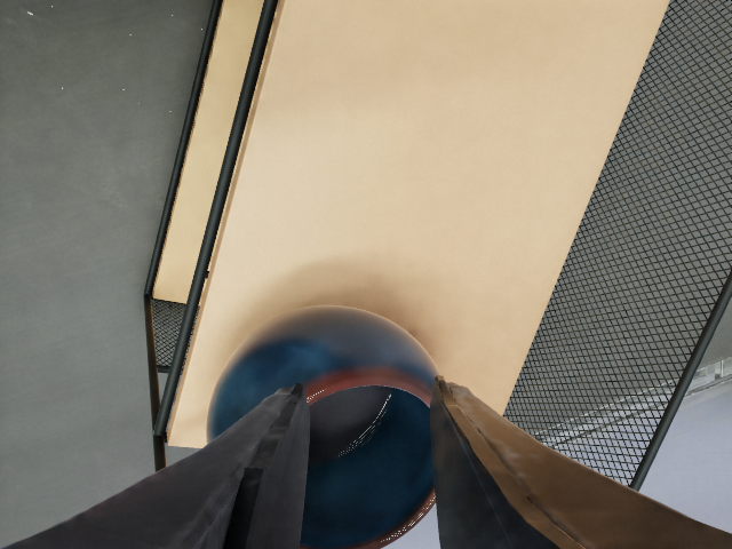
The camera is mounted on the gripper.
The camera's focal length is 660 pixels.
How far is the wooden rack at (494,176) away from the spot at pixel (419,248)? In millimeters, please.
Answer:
43 mm
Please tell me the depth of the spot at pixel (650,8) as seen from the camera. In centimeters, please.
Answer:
26.8 cm
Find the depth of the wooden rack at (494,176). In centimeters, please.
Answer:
27.1 cm
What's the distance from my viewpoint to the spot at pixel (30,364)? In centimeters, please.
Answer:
40.9 cm
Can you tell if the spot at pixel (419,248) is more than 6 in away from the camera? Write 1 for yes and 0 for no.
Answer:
1
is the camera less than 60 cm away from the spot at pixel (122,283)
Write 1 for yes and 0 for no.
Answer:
1
